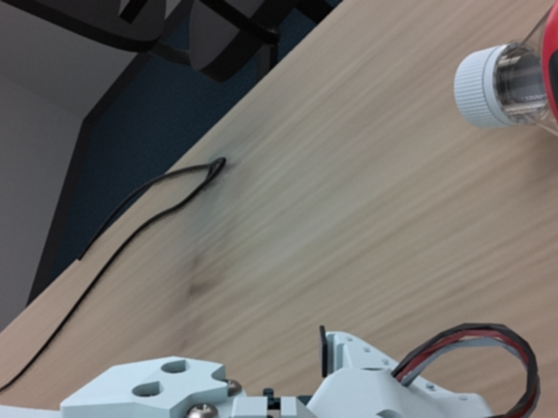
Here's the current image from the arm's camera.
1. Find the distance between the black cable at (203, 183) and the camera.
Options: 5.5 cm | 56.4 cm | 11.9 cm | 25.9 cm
56.4 cm
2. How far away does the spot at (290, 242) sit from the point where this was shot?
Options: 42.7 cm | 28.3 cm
42.7 cm
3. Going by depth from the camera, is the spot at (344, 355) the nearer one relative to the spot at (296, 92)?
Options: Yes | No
Yes
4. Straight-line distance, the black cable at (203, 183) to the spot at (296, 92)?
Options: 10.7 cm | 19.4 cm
10.7 cm
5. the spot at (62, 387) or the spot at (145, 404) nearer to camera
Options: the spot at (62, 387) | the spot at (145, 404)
the spot at (145, 404)
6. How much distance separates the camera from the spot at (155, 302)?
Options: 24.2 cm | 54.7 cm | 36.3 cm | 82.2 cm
54.7 cm
